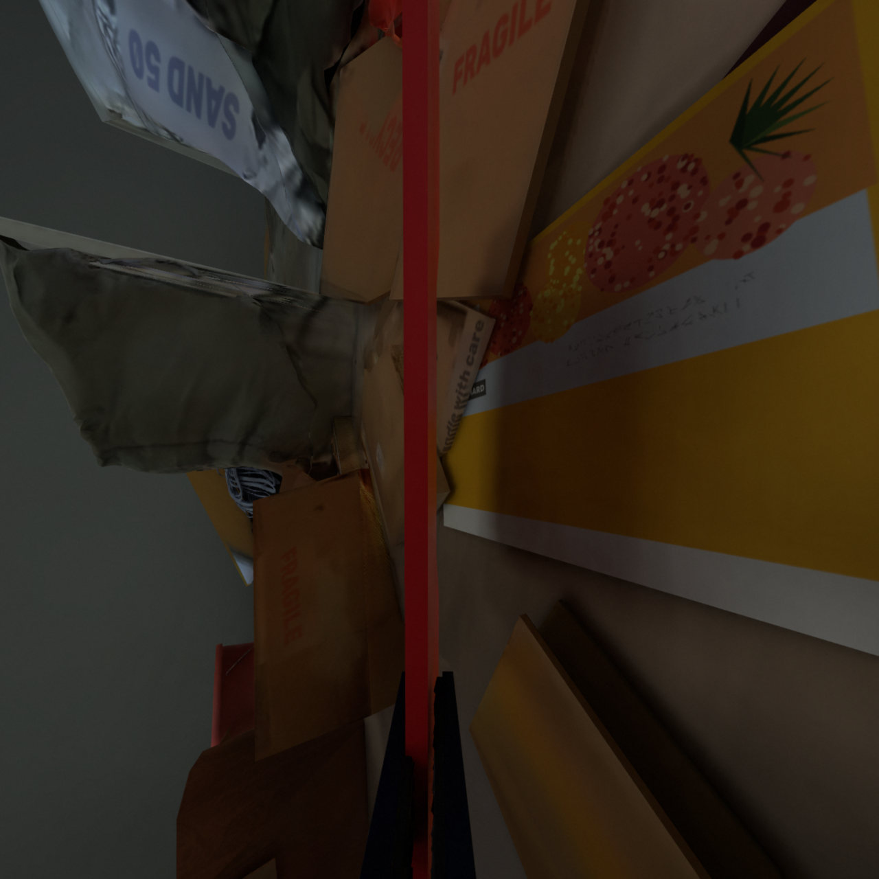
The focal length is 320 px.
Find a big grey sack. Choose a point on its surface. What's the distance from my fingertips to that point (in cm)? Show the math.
Where the fingertips would meet: at (427, 708), depth ≈ 11.3 cm
Big grey sack: at (137, 363), depth ≈ 58.5 cm
Ahead = object depth - fingertip depth = 58.5 - 11.3 = 47.2 cm
Right of the fingertips ≈ -54.8 cm
Down from the fingertips ≈ -23.4 cm
Distance = √(ahead² + right² + down²) = √(47.2² + (-54.8)² + (-23.4)²) = 76.0 cm
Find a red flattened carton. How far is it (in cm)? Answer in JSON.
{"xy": [427, 602], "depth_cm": 8.3}
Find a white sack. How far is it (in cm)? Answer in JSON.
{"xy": [144, 62], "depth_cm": 66.8}
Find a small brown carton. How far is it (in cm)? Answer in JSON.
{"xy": [577, 715], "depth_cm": 21.4}
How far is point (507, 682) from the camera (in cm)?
28.1
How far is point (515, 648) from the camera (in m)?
0.265
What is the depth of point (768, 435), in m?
0.159
